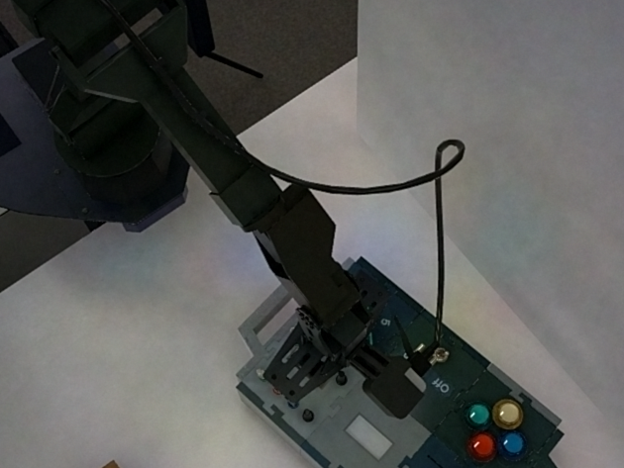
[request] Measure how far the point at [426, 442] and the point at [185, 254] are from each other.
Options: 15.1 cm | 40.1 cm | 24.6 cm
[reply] 40.1 cm
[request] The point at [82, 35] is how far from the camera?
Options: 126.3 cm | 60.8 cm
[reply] 60.8 cm
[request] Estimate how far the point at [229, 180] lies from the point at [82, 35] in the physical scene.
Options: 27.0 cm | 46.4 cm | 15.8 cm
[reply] 15.8 cm
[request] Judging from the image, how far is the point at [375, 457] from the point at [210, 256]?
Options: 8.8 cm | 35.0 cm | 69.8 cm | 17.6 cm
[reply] 35.0 cm
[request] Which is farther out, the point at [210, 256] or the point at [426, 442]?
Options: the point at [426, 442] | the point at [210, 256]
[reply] the point at [210, 256]
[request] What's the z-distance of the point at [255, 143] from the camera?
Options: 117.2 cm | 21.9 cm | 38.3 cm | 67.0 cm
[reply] 117.2 cm
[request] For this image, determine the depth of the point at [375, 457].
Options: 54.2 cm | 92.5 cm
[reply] 92.5 cm
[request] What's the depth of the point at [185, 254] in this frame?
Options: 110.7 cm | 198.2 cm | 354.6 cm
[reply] 110.7 cm
